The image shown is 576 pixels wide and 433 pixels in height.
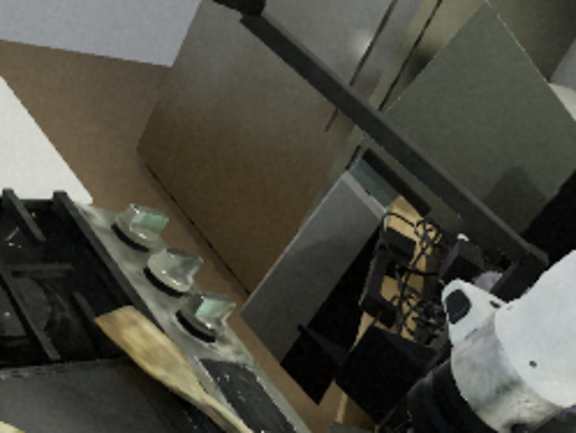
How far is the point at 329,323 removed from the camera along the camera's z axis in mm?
2015

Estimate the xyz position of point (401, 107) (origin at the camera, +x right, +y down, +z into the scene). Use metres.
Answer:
(0.230, -0.219, 1.943)

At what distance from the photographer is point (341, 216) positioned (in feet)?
6.30

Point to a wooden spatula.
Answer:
(179, 371)

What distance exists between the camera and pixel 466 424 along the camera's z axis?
0.70 m

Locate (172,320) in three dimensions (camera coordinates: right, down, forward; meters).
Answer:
(-0.118, 0.107, 0.992)

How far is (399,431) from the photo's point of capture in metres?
0.75

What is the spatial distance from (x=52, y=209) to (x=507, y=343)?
1.885 feet

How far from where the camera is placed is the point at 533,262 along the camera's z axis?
1126 mm

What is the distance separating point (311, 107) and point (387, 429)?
1495 mm

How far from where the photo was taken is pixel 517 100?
6.206 feet

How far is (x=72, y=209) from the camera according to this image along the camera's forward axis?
3.396ft

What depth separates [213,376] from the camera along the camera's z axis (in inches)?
37.26

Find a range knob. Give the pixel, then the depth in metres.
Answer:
(202, 304), 0.987 metres

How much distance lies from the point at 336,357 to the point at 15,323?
0.57m

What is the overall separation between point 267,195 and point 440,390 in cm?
204.7
